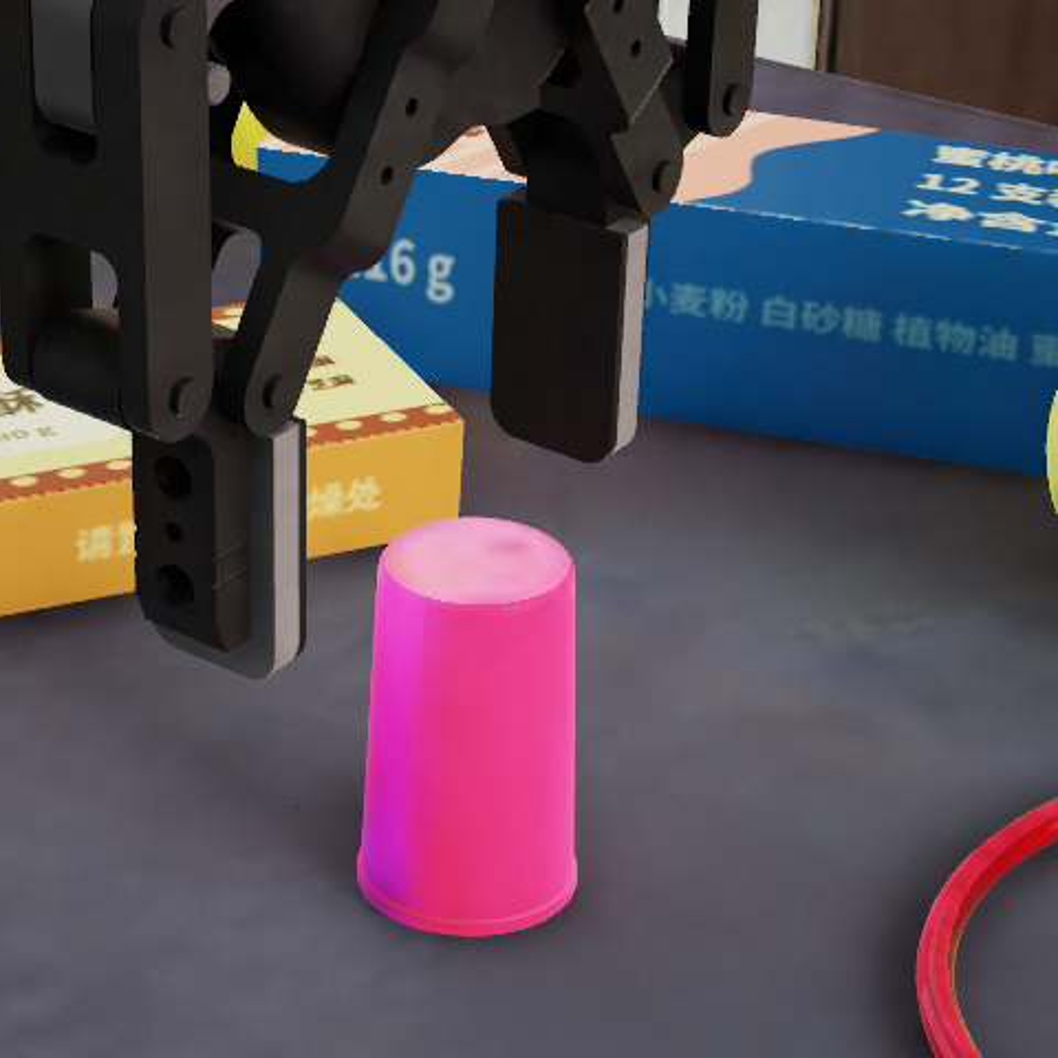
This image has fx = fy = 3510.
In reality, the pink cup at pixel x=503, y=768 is 3.0 centimeters wide.
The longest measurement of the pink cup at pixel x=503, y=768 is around 6.1 centimeters.
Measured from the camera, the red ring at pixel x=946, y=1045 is 48.3 centimeters away.
